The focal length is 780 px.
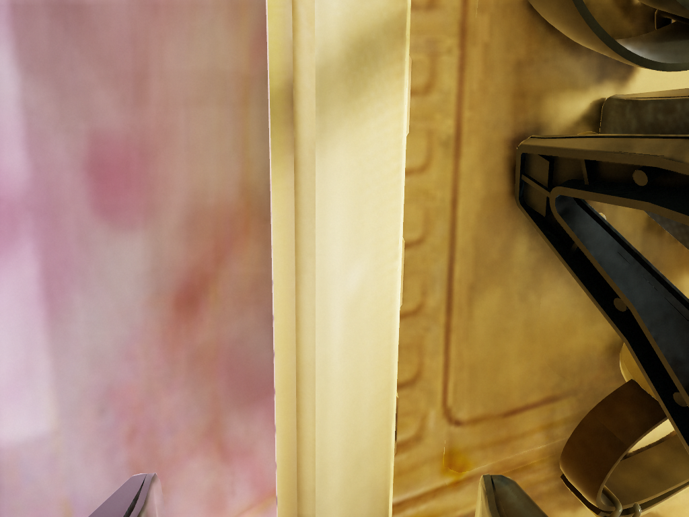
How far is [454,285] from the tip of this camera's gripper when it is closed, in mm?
66

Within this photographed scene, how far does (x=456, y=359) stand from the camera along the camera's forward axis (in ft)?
0.522

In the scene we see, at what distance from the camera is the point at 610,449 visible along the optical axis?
16.3 cm

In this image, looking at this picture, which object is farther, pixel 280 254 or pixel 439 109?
pixel 439 109

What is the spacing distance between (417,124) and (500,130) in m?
0.019

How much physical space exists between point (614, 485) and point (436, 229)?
0.275ft

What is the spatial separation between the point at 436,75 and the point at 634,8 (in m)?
0.049

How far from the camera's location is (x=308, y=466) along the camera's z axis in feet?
0.229

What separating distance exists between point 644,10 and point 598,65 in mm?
15

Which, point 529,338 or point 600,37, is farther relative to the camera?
point 529,338

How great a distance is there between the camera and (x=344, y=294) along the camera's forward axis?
6.4 cm

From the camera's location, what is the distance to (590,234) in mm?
139

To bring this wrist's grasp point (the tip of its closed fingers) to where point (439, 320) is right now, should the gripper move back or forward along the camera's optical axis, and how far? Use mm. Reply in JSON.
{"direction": "forward", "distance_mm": 55}

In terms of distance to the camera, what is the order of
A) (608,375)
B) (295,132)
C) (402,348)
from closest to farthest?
(295,132), (402,348), (608,375)

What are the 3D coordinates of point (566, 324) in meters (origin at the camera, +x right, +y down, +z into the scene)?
(0.049, 0.015, 0.173)

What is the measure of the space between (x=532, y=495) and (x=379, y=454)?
127 mm

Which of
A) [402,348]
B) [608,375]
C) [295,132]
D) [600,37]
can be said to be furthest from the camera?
[608,375]

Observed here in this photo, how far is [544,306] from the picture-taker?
6.60 inches

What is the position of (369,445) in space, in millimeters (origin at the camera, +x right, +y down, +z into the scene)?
(2, 17, 70)

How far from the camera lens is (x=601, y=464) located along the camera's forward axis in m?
0.164

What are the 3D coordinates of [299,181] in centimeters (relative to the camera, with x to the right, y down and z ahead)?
(-0.4, -0.6, 6.2)

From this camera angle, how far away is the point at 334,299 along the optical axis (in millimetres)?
64

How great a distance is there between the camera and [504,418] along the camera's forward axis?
172 mm

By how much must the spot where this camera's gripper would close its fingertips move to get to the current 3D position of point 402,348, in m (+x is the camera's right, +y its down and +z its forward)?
(0.015, -0.016, 0.052)

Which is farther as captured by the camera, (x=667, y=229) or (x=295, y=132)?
(x=667, y=229)

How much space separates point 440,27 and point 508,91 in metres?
0.020
